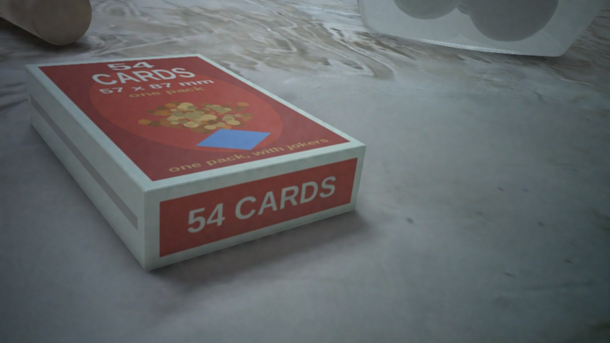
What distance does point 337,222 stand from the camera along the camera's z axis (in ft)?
0.470

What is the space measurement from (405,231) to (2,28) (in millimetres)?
237

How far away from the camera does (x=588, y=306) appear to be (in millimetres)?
122

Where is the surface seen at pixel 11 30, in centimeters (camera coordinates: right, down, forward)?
(-14.5, -6.9, 27.6)

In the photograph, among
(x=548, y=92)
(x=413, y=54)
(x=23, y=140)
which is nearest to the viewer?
(x=23, y=140)

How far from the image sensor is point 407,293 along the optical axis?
0.119m

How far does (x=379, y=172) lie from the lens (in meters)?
0.173

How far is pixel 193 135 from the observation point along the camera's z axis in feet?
0.443

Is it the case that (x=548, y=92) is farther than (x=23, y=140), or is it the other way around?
(x=548, y=92)

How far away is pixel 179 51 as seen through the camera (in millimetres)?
276

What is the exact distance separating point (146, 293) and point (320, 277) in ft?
0.119

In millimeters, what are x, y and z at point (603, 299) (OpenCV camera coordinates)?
(67, 29, 126)

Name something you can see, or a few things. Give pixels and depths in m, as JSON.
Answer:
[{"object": "red card pack", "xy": [205, 192], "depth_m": 0.116}]

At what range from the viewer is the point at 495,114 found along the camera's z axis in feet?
0.794

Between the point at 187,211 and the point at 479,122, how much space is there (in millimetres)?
150

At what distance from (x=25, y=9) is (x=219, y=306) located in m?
0.200

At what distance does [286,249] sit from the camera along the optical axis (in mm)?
129

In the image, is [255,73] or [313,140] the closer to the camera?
[313,140]
